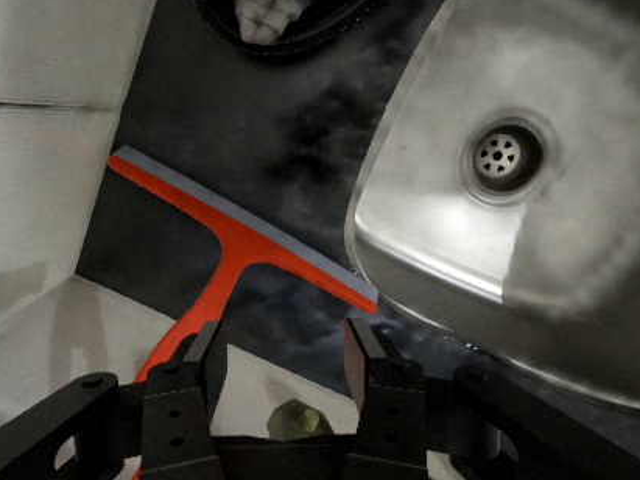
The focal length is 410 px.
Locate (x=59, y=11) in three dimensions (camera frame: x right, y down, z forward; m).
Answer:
(-0.133, -0.116, 0.194)

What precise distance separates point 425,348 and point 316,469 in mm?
325

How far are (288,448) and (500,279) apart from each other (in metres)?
0.56

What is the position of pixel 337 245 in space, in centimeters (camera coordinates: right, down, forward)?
(1.3, 0.5, 34.8)

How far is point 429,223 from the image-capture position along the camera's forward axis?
0.56m

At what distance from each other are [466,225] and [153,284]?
0.41 meters

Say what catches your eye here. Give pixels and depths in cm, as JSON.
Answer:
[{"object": "orange squeegee", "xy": [240, 232], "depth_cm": 30.8}]

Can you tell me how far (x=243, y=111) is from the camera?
31.3cm

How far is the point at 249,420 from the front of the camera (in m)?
0.30

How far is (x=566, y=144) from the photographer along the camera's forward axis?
0.55m

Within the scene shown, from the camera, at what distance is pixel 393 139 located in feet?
1.72

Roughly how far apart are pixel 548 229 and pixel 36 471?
618 millimetres

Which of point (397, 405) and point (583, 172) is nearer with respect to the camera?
point (397, 405)

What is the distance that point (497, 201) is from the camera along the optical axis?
0.57 meters

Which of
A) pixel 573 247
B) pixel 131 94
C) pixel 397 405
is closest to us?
pixel 397 405

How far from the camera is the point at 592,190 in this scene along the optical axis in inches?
22.10

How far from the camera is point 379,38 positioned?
303mm

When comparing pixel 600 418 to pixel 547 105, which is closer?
pixel 600 418
